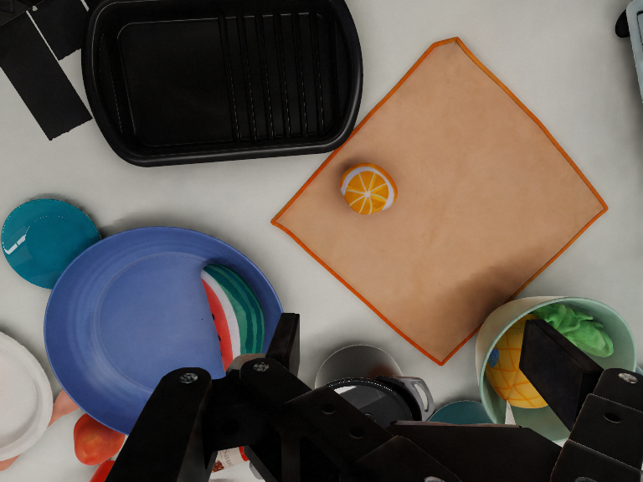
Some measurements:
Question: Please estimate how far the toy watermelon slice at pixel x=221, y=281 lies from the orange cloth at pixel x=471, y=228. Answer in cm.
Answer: 28.4 centimeters

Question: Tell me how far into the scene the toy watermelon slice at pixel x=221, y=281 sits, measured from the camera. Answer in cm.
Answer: 40.5 centimeters

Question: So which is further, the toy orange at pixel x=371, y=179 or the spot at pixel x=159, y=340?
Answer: the spot at pixel x=159, y=340

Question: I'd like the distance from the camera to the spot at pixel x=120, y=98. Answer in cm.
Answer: 38.2 centimeters

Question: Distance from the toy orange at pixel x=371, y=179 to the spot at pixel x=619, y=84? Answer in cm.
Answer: 30.1 centimeters

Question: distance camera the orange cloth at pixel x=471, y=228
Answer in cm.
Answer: 45.4 centimeters

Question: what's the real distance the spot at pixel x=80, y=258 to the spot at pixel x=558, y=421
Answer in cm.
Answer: 53.6 centimeters

